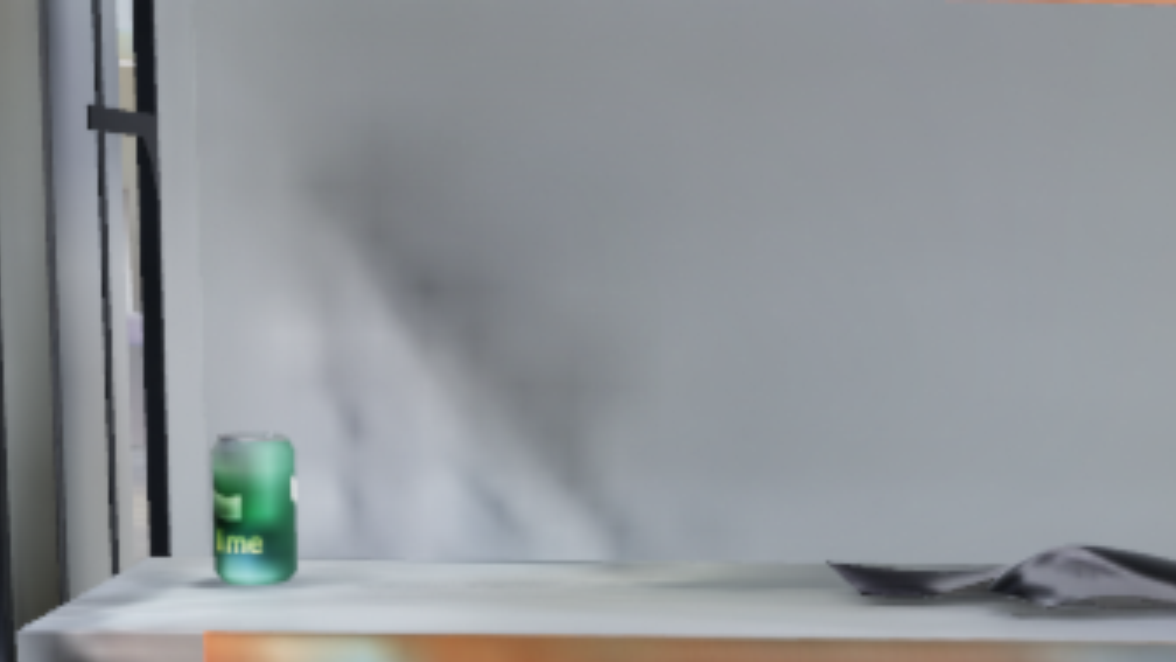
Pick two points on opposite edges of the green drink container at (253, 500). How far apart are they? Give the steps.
Real span ≈ 11.3 cm
Edge pixels: (253, 441), (253, 584)
Apparent span = 584 - 441 = 143 px
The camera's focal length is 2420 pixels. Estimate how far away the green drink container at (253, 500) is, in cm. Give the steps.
Distance from the camera = focal length · real span / apparent span = 2420 · 11.3 / 143 = 191.2 cm
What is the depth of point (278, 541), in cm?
190.8
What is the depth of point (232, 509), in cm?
189.6
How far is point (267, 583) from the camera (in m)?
1.914
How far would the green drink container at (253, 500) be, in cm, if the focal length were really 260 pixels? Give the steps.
Distance from the camera = focal length · real span / apparent span = 260 · 11.3 / 143 = 20.5 cm
